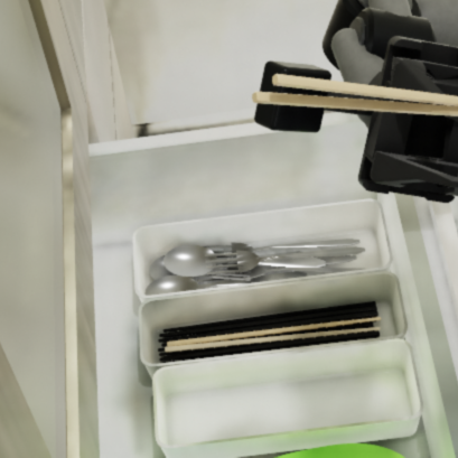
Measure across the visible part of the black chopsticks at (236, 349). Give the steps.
Physical size ~ 23.2 cm
Edge pixels: (159, 359), (377, 333)
Size in pixels = sqrt((377 - 159)**2 + (359 - 333)**2) = 220 px
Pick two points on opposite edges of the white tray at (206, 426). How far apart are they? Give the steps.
Physical size ~ 27.1 cm
Edge pixels: (154, 417), (419, 385)
Size in pixels = sqrt((419 - 154)**2 + (417 - 385)**2) = 267 px
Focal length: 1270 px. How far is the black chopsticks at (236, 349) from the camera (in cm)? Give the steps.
Depth = focal length * physical size / size in pixels = 1270 * 23.2 / 220 = 133.9 cm
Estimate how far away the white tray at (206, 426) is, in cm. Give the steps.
Depth = focal length * physical size / size in pixels = 1270 * 27.1 / 267 = 128.9 cm
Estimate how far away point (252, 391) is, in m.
1.321
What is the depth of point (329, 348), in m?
1.291
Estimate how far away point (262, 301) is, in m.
1.361
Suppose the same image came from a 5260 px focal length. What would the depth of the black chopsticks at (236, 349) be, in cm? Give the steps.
Depth = focal length * physical size / size in pixels = 5260 * 23.2 / 220 = 554.7 cm
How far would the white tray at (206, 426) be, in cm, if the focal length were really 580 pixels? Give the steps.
Depth = focal length * physical size / size in pixels = 580 * 27.1 / 267 = 58.9 cm
